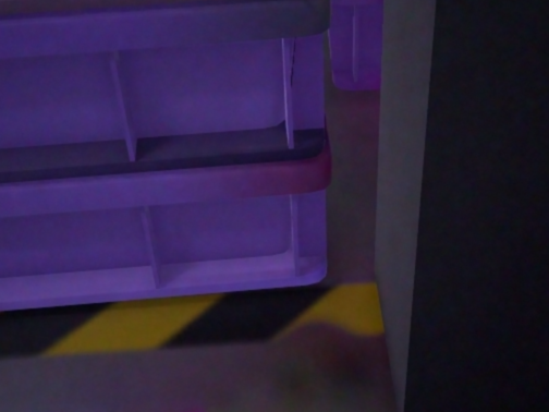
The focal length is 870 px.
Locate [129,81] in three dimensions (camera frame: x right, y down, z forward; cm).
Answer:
(-8.4, -7.2, 50.5)

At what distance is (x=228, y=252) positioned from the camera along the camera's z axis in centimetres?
60.6

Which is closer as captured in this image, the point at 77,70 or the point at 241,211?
the point at 77,70

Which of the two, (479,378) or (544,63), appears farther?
(479,378)

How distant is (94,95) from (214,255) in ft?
0.499

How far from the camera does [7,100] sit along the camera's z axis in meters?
0.510

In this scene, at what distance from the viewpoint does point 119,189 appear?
20.83 inches

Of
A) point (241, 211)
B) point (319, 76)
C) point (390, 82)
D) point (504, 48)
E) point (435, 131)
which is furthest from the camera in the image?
point (241, 211)

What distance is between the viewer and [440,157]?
382mm

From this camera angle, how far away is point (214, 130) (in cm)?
53.8

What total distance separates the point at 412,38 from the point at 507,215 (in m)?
0.094

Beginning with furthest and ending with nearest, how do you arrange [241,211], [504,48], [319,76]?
[241,211], [319,76], [504,48]

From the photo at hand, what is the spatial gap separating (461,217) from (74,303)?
301 mm

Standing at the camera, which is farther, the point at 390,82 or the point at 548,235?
the point at 390,82

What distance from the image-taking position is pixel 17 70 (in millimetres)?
494

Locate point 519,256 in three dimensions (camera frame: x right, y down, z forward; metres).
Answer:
(0.120, 0.025, 0.424)

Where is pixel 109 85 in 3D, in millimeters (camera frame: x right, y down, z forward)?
(-96, -70, 506)

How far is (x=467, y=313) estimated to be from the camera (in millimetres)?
451

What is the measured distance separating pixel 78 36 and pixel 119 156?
0.291 feet

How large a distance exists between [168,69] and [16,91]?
0.088m

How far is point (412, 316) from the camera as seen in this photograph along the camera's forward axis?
0.451 metres

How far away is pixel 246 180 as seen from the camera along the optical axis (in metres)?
0.531

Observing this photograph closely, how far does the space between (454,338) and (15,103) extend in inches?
11.19
